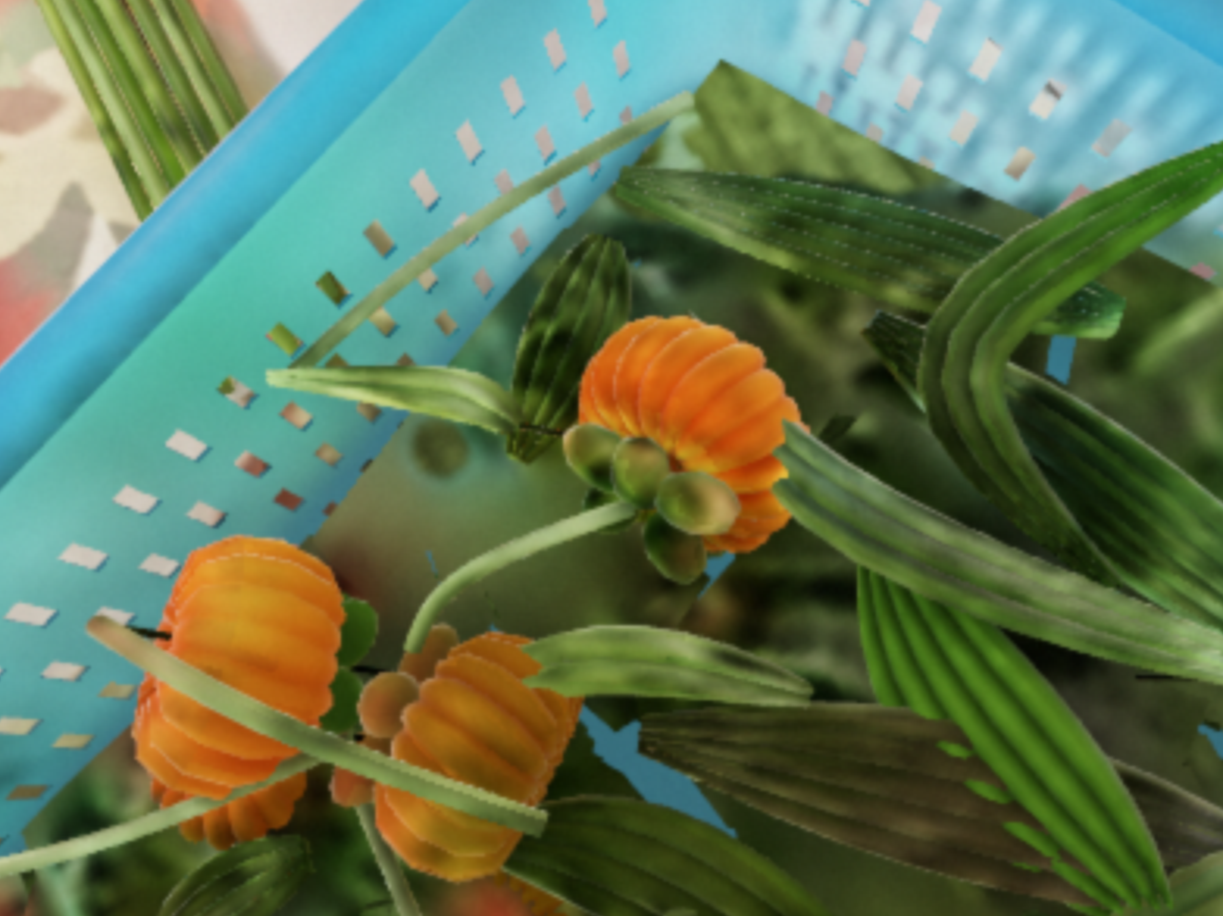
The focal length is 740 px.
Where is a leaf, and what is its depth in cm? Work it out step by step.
Pixel: (827, 245)
Opposite edges: (793, 271), (817, 184)
Size in pixels = sqrt((817 - 793)^2 + (271 - 184)^2) = 90 px
Real size ≈ 1.5 cm
Depth = focal length * real size / size in pixels = 740 * 1.5 / 90 = 12.3 cm
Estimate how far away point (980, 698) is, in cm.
8.9
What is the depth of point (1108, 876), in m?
0.087
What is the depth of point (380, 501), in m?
0.119
